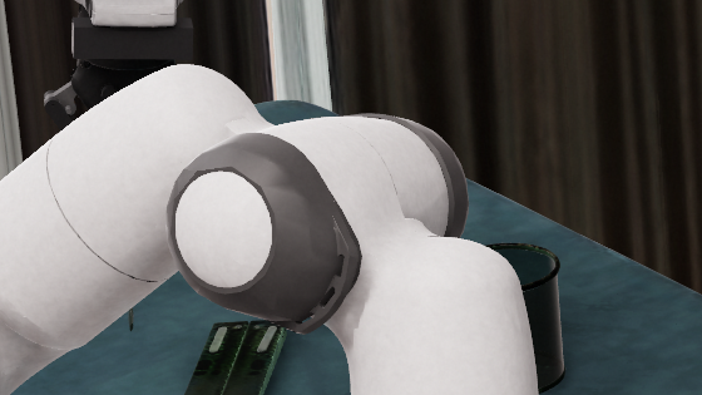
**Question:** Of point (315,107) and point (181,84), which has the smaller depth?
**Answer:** point (181,84)

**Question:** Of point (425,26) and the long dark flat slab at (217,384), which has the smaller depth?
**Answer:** long dark flat slab at (217,384)

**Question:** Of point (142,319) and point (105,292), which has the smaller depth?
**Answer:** point (105,292)

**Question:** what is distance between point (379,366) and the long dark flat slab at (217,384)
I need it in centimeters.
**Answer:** 99

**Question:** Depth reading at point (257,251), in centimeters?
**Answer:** 278

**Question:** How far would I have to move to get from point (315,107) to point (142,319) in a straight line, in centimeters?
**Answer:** 45

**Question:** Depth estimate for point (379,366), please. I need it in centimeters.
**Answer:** 281

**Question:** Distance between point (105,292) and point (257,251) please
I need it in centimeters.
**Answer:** 18

